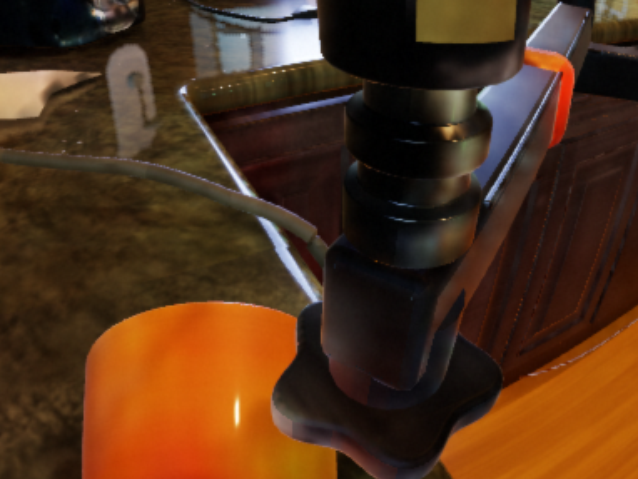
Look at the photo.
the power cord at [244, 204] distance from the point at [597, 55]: 7.8 inches
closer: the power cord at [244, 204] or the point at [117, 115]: The power cord at [244, 204]
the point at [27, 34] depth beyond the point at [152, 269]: 13.2 inches
